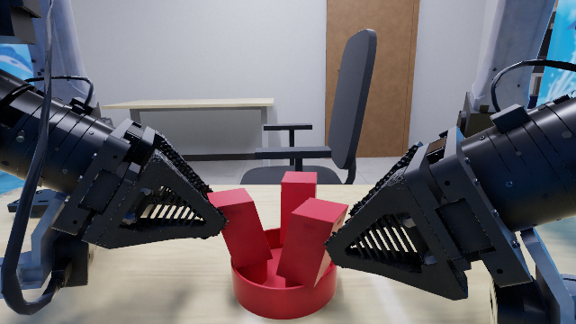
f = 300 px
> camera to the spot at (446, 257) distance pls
14.2 cm
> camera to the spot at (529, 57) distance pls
34.1 cm
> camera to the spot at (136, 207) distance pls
19.1 cm
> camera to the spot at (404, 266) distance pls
16.6 cm
